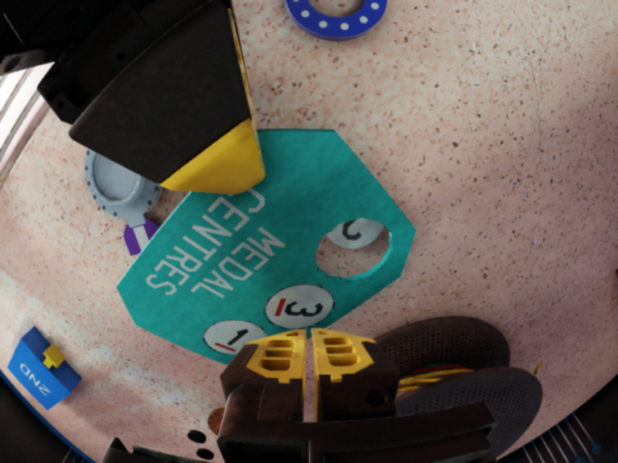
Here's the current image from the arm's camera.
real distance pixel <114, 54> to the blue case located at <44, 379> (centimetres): 38.7
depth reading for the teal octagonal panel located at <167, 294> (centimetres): 14.6
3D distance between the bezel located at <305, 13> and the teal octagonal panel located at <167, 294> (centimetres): 17.7
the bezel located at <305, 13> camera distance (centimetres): 13.9
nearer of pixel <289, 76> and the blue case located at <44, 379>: pixel <289, 76>
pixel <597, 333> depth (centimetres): 23.3
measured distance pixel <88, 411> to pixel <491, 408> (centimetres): 47.7
